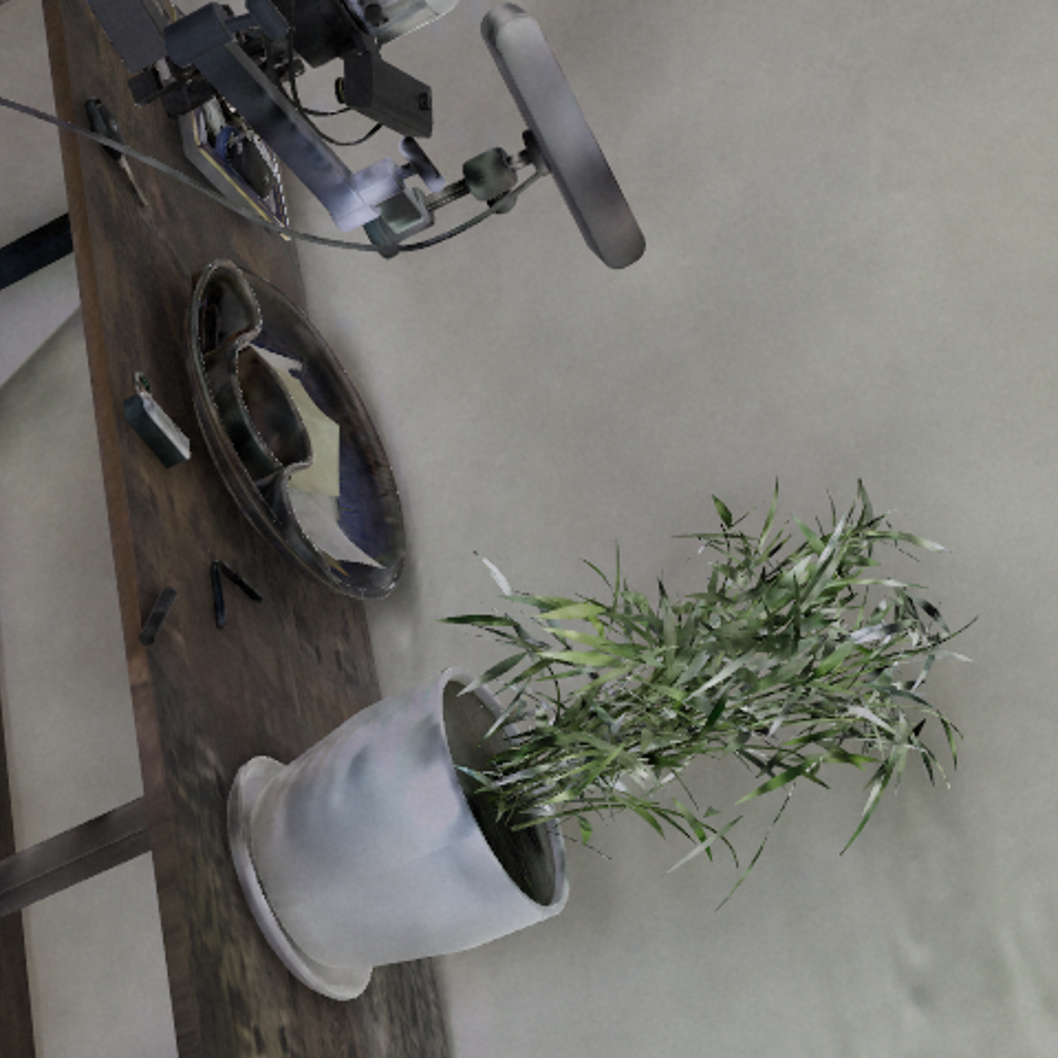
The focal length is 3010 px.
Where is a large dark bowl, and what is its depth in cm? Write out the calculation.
Position in the image: (283, 450)
Edges: (204, 264), (371, 599)
Size in the image = sqrt((371 - 204)**2 + (599 - 264)**2) = 374 px
True size ~ 27.6 cm
Distance = focal length * true size / size in the image = 3010 * 27.6 / 374 = 222.1 cm
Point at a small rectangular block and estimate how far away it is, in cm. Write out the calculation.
Position in the image: (159, 424)
Edges: (133, 394), (180, 462)
Size in the image = sqrt((180 - 133)**2 + (462 - 394)**2) = 83 px
True size ~ 5.8 cm
Distance = focal length * true size / size in the image = 3010 * 5.8 / 83 = 210.3 cm
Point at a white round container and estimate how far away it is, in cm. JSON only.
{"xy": [336, 988], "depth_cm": 193.6}
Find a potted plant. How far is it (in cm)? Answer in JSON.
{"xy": [422, 785], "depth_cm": 184.4}
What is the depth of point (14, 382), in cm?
267.2
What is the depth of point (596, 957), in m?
2.086
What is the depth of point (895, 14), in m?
2.356
